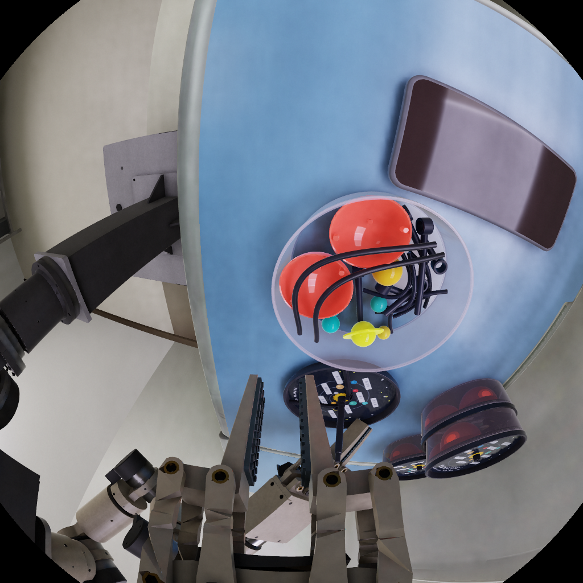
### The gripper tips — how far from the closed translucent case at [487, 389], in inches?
About 9.2 inches

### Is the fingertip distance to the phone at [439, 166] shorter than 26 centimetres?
Yes

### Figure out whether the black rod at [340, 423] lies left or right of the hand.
Right

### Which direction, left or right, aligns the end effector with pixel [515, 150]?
Right

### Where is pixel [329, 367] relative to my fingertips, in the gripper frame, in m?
Right by 0.040 metres, down by 0.046 metres, forward by 0.077 metres

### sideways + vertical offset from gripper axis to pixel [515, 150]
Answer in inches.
Right by 5.8 inches, up by 5.7 inches

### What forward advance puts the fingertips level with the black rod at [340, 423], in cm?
About 6.0 centimetres

